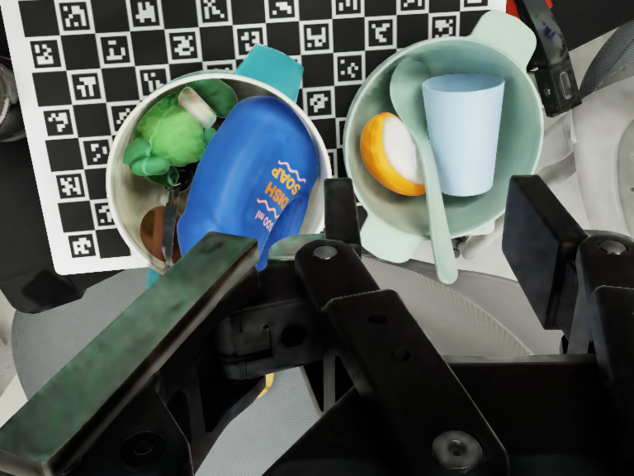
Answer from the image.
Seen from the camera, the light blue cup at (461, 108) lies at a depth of 38.3 centimetres.
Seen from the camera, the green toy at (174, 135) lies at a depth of 38.1 centimetres.
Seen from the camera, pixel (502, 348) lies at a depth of 46.4 centimetres.
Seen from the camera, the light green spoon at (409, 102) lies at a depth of 41.6 centimetres.
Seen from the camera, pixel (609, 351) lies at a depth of 9.3 centimetres.
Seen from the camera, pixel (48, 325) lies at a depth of 81.6 centimetres.
